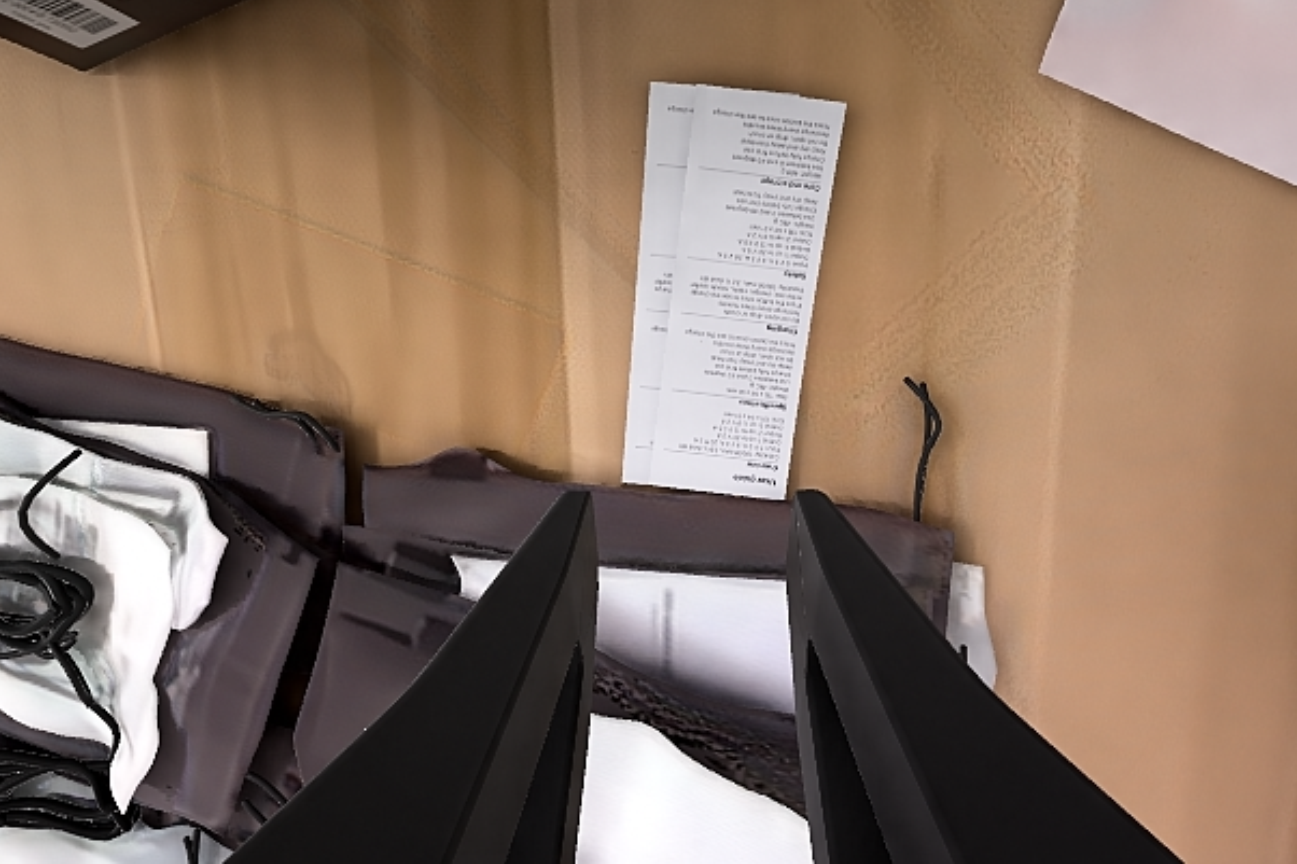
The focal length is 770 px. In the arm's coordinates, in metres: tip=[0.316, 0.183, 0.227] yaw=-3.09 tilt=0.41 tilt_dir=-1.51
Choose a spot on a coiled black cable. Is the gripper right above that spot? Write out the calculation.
Coiled black cable: pixel (72, 595)
Going straight down, the gripper lands at: (690, 307)
Gap right in the image: about -0.201 m
Gap up in the image: about -0.090 m
Image right, in the arm's axes = (cos(yaw), sin(yaw)) = (cos(-3.09), sin(-3.09)) = (-0.999, -0.052)
Image up, in the arm's axes = (-sin(yaw), cos(yaw)) = (0.052, -0.999)
Move = gap right * image right + gap up * image up = -0.201 * (-0.999, -0.052) + (-0.090) * (0.052, -0.999) = (0.196, 0.100) m
Goal = tip + move = (0.316, 0.183) + (0.196, 0.100) = (0.512, 0.283) m
Distance to move = sqrt(0.196^2 + 0.100^2) = 0.220 m
Lined up (within 0.02 m)? 0.220 >= 0.02, so no
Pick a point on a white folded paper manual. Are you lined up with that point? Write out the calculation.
White folded paper manual: pixel (755, 259)
Going straight down, the gripper lands at: (690, 307)
Gap right in the image: about 0.021 m
Gap up in the image: about 0.017 m
Image right, in the arm's axes = (cos(yaw), sin(yaw)) = (cos(-3.09), sin(-3.09)) = (-0.999, -0.052)
Image up, in the arm's axes = (-sin(yaw), cos(yaw)) = (0.052, -0.999)
Move = gap right * image right + gap up * image up = 0.021 * (-0.999, -0.052) + 0.017 * (0.052, -0.999) = (-0.020, -0.018) m
Goal = tip + move = (0.316, 0.183) + (-0.020, -0.018) = (0.296, 0.165) m
Distance to move = sqrt((-0.020)^2 + (-0.018)^2) = 0.027 m
Lined up (within 0.02 m)? 0.027 >= 0.02, so no
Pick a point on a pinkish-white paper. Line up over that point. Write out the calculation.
Pinkish-white paper: pixel (1183, 5)
Going straight down, the gripper lands at: (690, 307)
Gap right in the image: about 0.153 m
Gap up in the image: about 0.095 m
Image right, in the arm's axes = (cos(yaw), sin(yaw)) = (cos(-3.09), sin(-3.09)) = (-0.999, -0.052)
Image up, in the arm's axes = (-sin(yaw), cos(yaw)) = (0.052, -0.999)
Move = gap right * image right + gap up * image up = 0.153 * (-0.999, -0.052) + 0.095 * (0.052, -0.999) = (-0.148, -0.103) m
Goal = tip + move = (0.316, 0.183) + (-0.148, -0.103) = (0.168, 0.080) m
Distance to move = sqrt((-0.148)^2 + (-0.103)^2) = 0.180 m
Lined up before moving (within 0.02 m)? 0.180 >= 0.02, so no
